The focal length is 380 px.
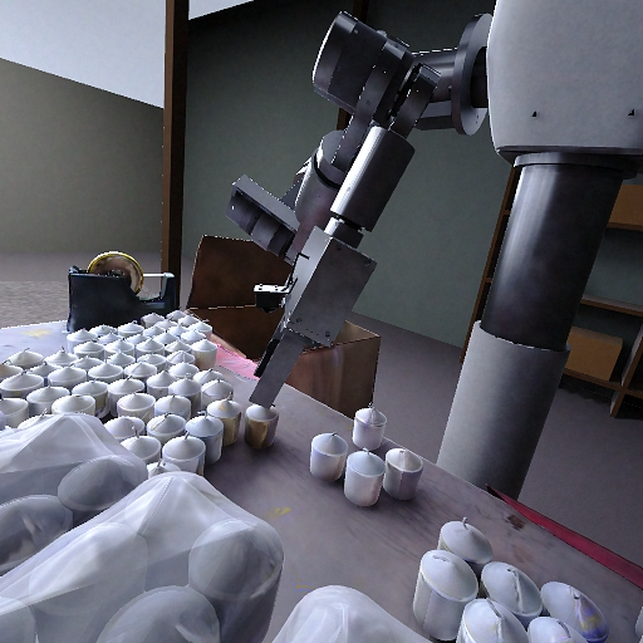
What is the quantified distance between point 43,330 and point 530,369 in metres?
0.819

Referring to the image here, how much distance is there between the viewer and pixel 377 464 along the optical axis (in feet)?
1.183

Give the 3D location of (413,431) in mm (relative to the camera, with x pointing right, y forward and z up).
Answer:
(485, 1977, -577)

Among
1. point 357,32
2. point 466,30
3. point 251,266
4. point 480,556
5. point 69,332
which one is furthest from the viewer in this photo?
point 251,266

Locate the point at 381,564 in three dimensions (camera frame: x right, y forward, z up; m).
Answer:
(0.048, 0.306, -0.197)

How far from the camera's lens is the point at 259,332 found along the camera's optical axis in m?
1.099

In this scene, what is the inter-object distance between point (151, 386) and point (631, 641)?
19.37 inches

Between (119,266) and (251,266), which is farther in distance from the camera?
(251,266)

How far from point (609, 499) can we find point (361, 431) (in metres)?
1.859

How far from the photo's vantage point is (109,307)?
0.672 metres

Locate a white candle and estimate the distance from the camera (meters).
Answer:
(441, 604), 0.246 meters

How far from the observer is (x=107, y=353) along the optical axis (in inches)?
20.55

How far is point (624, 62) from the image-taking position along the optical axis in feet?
1.531

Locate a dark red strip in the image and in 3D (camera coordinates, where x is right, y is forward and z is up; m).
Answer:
[604, 554], at (0.259, 0.344, -0.213)

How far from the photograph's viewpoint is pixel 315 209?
47.1 cm

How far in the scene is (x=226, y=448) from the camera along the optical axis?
0.416 metres

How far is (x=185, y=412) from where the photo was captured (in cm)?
41.0

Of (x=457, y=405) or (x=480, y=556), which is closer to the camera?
(x=480, y=556)

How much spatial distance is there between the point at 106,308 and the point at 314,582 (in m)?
0.584
